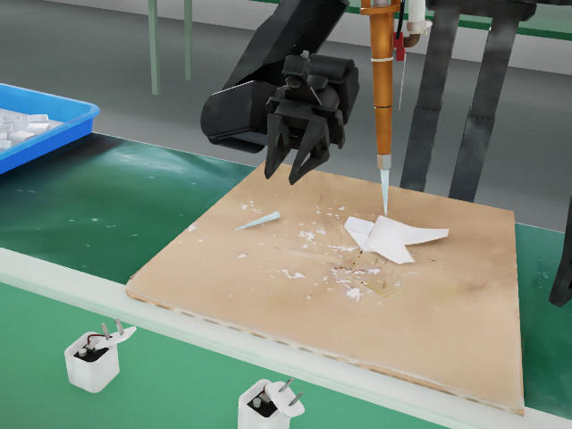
Estimate the true distance between the brown cardboard board @ 292,267 and the white plug housing @ 93,361. Answer: 23.7 cm
Estimate the true distance between pixel 218,388 and the white paper tissue @ 389,235. Answer: 30.5 cm
Estimate the true distance between pixel 298,38 and pixel 437,211. Answer: 35.6 cm
Estimate the true distance between pixel 291,380 and pixel 228,231. Answer: 29.7 cm
Estimate the true distance between pixel 418,186 and pixel 292,248. Answer: 48.9 cm
distance camera the brown cardboard board @ 292,267 Answer: 59.4 cm
I want to know how far the white paper tissue @ 389,235 is from the camera. Answer: 66.3 cm
